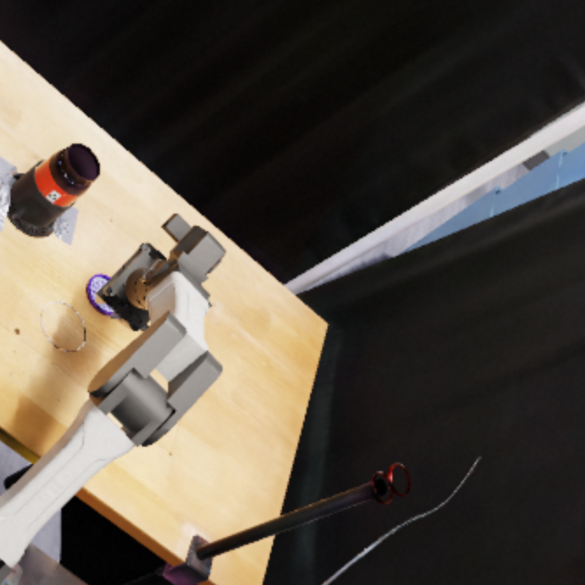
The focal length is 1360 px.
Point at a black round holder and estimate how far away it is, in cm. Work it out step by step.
Pixel: (25, 212)
Opposite edges: (14, 173), (54, 224)
Span in pixels = sqrt((54 - 14)^2 + (224 - 173)^2) = 65 px
Physical span ≈ 9.6 cm
Depth = focal length * physical span / span in pixels = 1360 * 9.6 / 65 = 200.9 cm
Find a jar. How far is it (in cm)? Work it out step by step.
Pixel: (65, 181)
Opposite edges: (44, 196), (90, 149)
Span in pixels = sqrt((90 - 44)^2 + (196 - 149)^2) = 66 px
Physical span ≈ 9.3 cm
Depth = focal length * physical span / span in pixels = 1360 * 9.3 / 66 = 191.6 cm
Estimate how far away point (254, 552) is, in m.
2.042
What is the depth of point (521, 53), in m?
2.124
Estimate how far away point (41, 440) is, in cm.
185.8
